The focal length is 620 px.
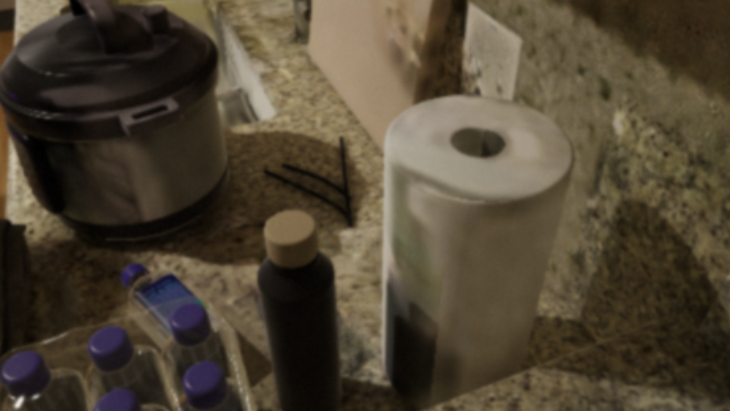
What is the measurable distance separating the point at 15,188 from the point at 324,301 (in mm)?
635

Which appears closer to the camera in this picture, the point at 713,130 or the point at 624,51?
the point at 713,130

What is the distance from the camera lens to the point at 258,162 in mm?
963

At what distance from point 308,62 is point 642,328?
838mm

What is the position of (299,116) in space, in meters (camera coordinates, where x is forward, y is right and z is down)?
(1.063, -0.113, -0.153)

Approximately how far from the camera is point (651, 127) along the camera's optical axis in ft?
1.767

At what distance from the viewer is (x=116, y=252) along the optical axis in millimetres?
813

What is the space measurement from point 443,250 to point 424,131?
100 mm

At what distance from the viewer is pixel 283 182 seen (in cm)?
92.3

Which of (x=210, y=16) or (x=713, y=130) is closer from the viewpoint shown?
(x=713, y=130)

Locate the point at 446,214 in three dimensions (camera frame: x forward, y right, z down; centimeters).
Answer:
(45.7, 6.0, 0.6)

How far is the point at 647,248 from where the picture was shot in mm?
583

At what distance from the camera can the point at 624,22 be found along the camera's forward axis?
53.7 centimetres

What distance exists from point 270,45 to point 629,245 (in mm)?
887

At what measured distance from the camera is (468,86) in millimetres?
822

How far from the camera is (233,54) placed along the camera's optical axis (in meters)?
1.410

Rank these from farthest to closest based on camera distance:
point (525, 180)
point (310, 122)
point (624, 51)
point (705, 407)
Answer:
point (310, 122)
point (624, 51)
point (705, 407)
point (525, 180)

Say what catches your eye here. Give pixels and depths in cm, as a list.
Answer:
- paper towel roll [501,160]: 47.7 cm
- pressure cooker lid [142,65]: 70.8 cm
- black bottle [312,320]: 51.9 cm
